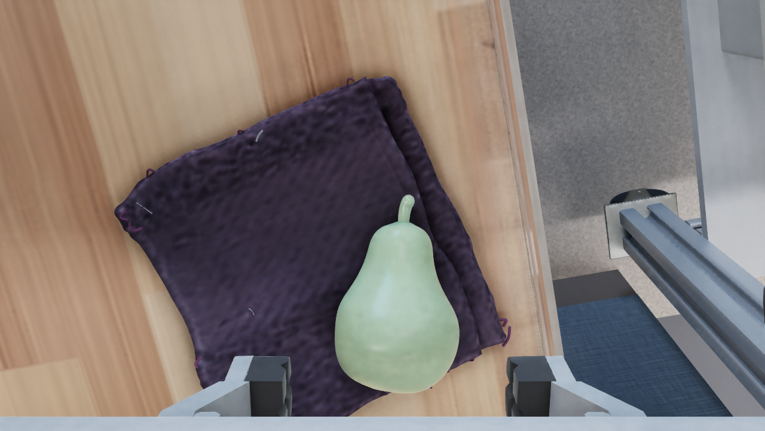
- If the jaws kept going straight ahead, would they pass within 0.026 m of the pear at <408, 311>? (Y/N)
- Y
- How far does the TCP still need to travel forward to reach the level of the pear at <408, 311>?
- Around 1.6 cm
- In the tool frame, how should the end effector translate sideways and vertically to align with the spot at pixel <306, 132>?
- Left: 2.8 cm, up: 6.0 cm
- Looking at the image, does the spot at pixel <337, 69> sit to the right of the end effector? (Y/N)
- N
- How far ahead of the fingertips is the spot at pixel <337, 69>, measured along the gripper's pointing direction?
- Around 6.3 cm
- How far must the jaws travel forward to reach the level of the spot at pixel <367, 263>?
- Around 3.3 cm
